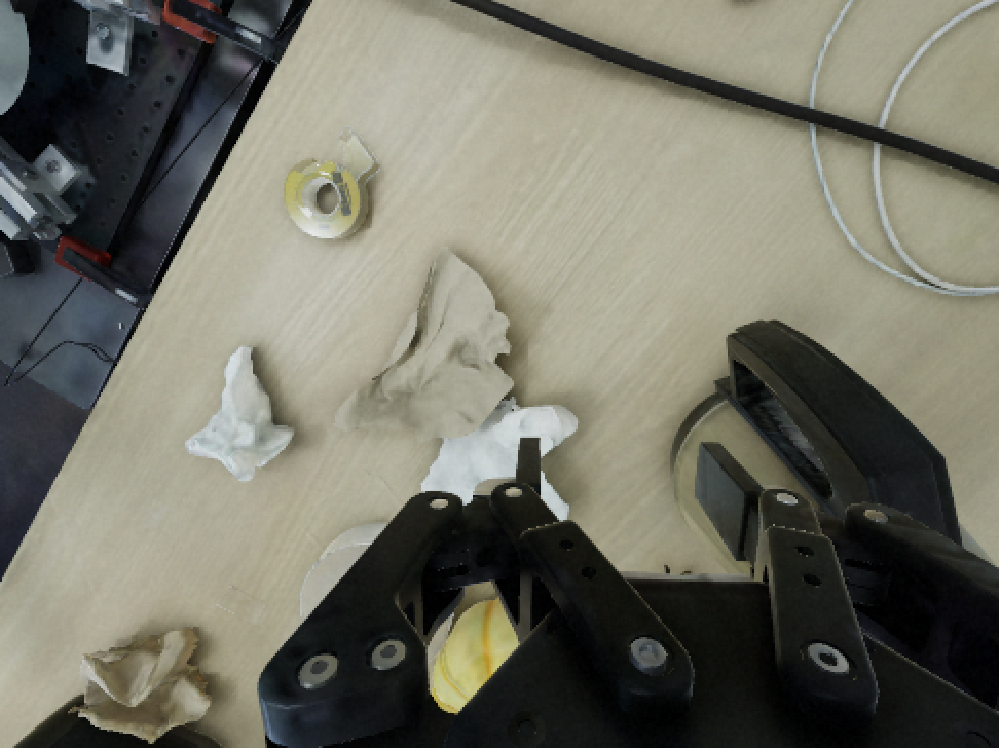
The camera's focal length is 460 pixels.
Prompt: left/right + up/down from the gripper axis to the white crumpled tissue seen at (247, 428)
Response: 9.7 inches left and 2.3 inches down

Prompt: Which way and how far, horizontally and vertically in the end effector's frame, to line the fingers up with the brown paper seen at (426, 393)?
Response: 4.5 inches left and 1.4 inches down

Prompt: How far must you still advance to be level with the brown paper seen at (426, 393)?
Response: about 7.3 inches

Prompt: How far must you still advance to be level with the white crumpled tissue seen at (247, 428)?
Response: about 6.6 inches

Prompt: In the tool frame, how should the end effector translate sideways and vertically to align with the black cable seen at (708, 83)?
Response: 3.3 inches right and 7.1 inches up

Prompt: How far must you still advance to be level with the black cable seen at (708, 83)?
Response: about 7.0 inches

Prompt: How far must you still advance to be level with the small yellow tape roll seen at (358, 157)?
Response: about 7.3 inches

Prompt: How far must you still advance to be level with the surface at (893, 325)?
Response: about 7.3 inches

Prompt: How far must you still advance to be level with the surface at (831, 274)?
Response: about 7.4 inches

